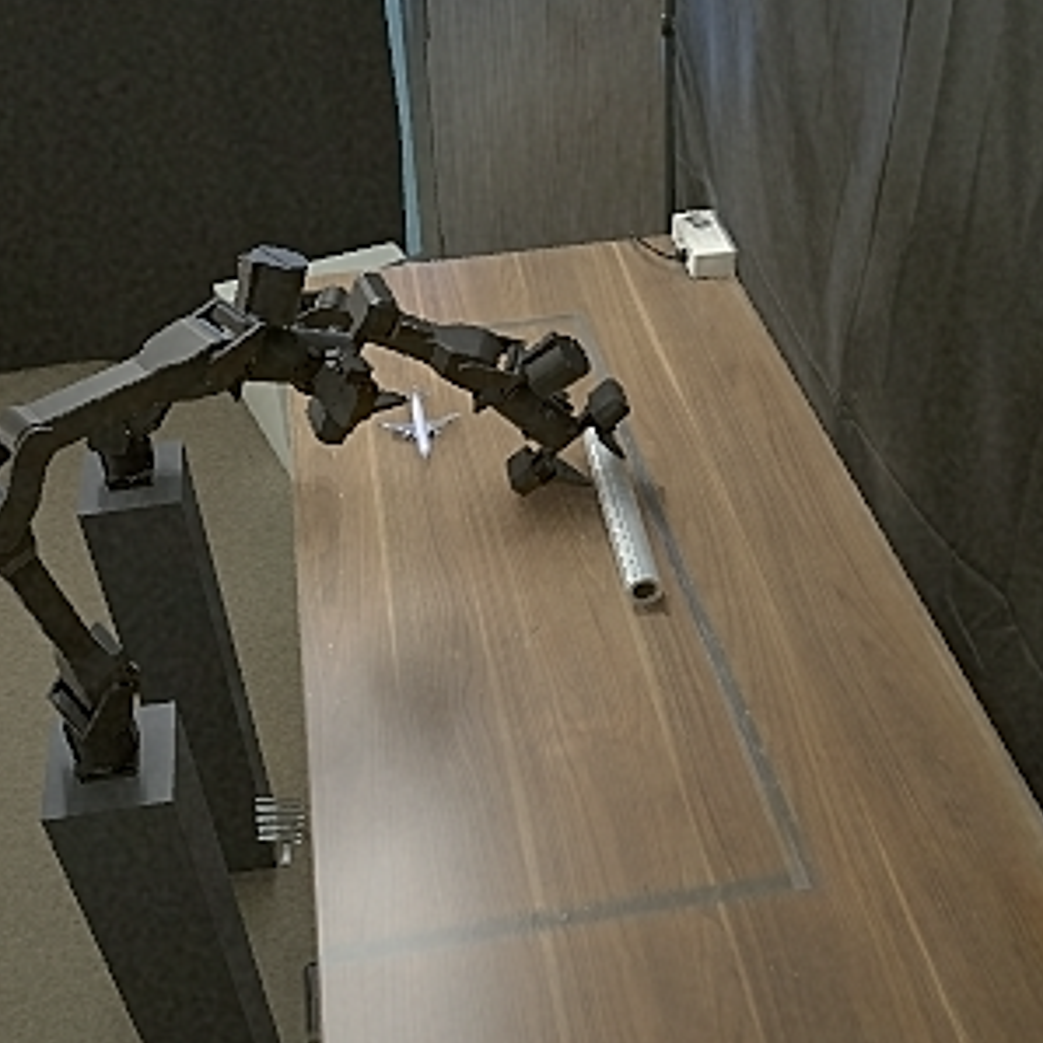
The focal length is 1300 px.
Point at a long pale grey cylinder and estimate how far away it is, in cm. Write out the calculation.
Pixel: (621, 558)
Edges: (572, 535), (638, 507)
Apparent size = √((638 − 572)² + (535 − 507)²) = 72 px
True size ≈ 9.2 cm
Depth = focal length × true size ÷ apparent size = 1300 × 9.2 ÷ 72 = 166.1 cm
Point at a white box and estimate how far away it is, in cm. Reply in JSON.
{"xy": [701, 253], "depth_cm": 207.2}
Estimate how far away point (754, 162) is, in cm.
190.3
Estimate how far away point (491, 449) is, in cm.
180.6
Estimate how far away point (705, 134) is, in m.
2.148
